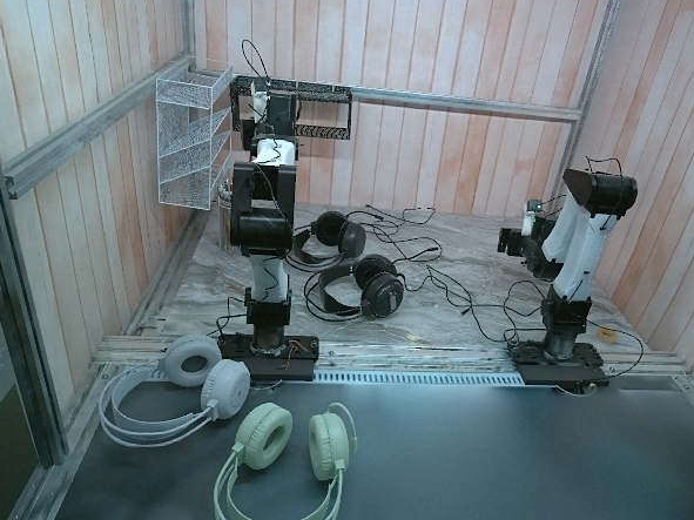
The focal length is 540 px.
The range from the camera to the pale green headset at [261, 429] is 81 cm.
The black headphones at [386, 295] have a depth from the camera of 118 cm.
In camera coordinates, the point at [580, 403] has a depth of 103 cm.
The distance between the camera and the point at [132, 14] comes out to 116 cm.
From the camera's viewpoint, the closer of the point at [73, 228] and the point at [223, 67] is the point at [73, 228].
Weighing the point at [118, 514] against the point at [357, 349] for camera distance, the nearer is the point at [118, 514].
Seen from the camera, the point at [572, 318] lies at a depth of 108 cm.
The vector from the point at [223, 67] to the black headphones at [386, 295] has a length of 88 cm.
